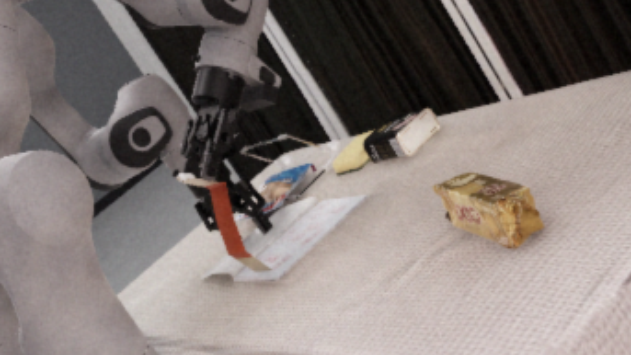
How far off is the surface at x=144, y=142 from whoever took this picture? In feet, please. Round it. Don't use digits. Five feet
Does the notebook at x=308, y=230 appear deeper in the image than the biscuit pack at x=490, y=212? Yep
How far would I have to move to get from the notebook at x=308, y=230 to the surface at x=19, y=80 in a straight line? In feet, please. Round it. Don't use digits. Two feet
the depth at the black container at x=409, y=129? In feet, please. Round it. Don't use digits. Five feet
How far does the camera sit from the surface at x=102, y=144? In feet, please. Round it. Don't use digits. Five feet
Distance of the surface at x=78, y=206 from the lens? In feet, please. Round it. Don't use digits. Three feet
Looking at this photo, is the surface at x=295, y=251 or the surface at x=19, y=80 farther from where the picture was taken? The surface at x=295, y=251
